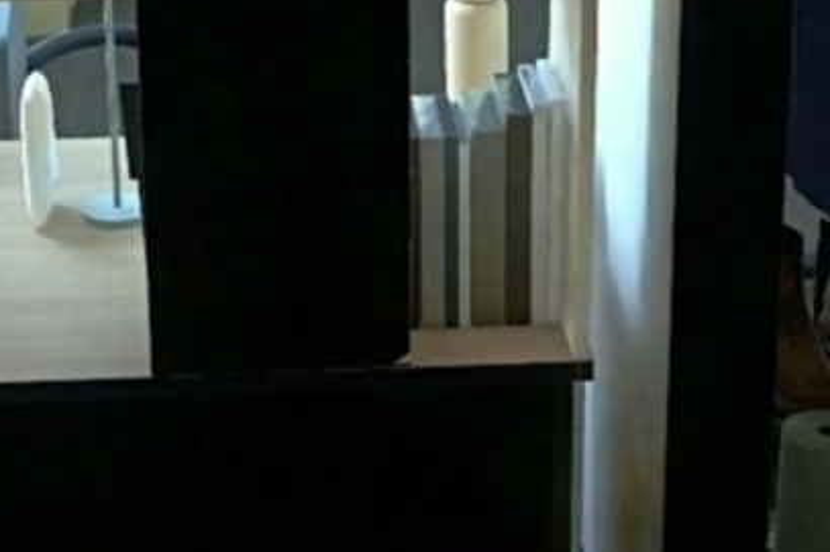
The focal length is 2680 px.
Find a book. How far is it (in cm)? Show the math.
Pixel: (465, 227)
Edge pixels: (459, 110), (467, 327)
Size in pixels = √((467 - 459)² + (327 - 110)²) = 217 px
Physical size ≈ 26.9 cm
Depth = focal length · physical size / size in pixels = 2680 · 26.9 / 217 = 332.2 cm
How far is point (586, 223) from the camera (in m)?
3.165
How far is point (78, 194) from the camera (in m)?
3.740
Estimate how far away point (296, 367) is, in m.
3.204
